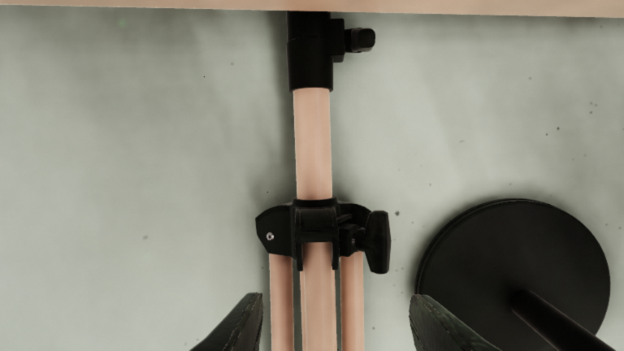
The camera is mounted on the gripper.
How close are the fingertips to the point at (306, 52), distance-wise? Use centimetres. Return JSON.
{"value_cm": 11.2}
Relative to where the hand is now, is the point at (54, 223) left or right? Return JSON.
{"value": "left"}
In this picture, the point at (570, 324) is left of the gripper or right? Return JSON.
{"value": "right"}
How deep is the point at (570, 324) relative to the fingertips, in the gripper's pointing direction? Use centimetres. Return JSON.
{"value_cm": 1.2}
Estimate the distance from the camera to the point at (54, 223). Use centimetres. Return JSON.
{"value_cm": 20.7}
